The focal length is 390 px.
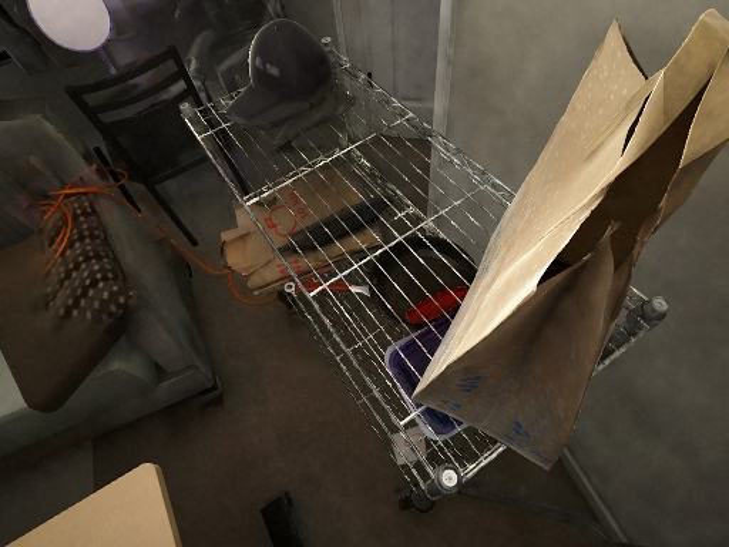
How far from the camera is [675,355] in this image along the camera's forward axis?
0.72m

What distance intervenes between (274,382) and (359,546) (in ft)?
2.10

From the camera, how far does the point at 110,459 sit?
148.0cm

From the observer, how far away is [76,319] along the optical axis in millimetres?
1061

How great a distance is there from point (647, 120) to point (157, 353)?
140.0 centimetres

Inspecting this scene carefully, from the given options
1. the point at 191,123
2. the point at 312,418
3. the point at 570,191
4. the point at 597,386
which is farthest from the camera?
the point at 312,418

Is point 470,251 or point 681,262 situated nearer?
point 681,262

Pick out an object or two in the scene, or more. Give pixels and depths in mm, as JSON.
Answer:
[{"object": "brown bag", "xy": [531, 345], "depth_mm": 363}, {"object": "dark gray cap", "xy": [284, 47], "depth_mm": 752}, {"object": "wire rack", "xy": [452, 475], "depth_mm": 458}]

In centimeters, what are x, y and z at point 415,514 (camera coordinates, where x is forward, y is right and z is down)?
(129.6, 16.6, 79.4)

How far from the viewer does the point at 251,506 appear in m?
1.35

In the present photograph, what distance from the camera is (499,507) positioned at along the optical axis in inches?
50.56

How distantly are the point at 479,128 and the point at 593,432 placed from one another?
88.8cm

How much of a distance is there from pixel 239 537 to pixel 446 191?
136.1cm

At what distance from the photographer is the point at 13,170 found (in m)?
1.22

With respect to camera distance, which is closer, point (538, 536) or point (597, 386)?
point (597, 386)

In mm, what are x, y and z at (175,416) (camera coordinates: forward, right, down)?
(1541, -738, 560)

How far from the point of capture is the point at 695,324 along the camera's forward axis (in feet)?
2.15

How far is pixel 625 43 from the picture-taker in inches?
12.72
